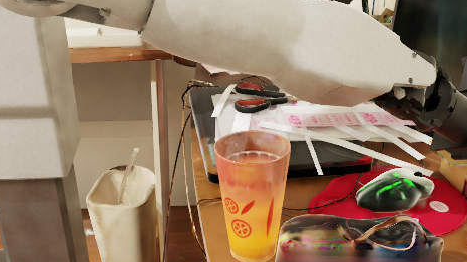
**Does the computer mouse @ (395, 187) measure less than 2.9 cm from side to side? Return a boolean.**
False

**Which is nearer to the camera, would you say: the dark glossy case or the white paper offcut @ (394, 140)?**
The dark glossy case.

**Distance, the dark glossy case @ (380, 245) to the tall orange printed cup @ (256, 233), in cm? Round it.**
15 cm.

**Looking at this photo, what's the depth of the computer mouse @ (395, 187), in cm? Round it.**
84 cm.

